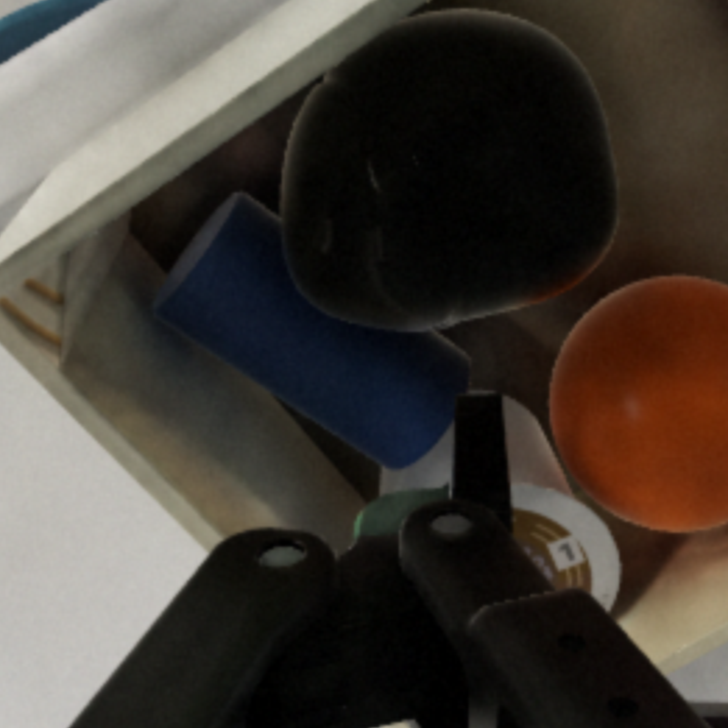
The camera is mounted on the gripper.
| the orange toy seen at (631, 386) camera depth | 0.187 meters |
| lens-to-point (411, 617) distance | 0.117 meters |
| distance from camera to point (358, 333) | 0.200 meters |
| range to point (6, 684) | 0.265 meters |
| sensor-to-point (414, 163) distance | 0.159 meters |
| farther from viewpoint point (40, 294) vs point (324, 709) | point (40, 294) |
